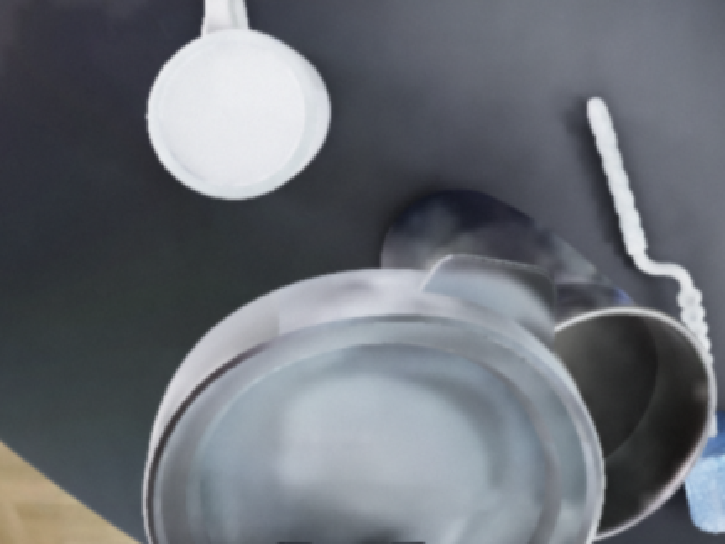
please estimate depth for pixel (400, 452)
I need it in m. I'd estimate 0.124 m.
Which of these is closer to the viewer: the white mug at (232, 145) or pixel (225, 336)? Pixel (225, 336) is nearer the lens.
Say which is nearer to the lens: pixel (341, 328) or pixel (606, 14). Should be pixel (341, 328).
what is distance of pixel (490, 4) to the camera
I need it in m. Roughly 0.371 m from the viewpoint.
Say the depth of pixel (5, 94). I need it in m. Pixel (5, 94) sits about 0.365 m away.
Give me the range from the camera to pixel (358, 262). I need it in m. About 0.405 m from the camera.
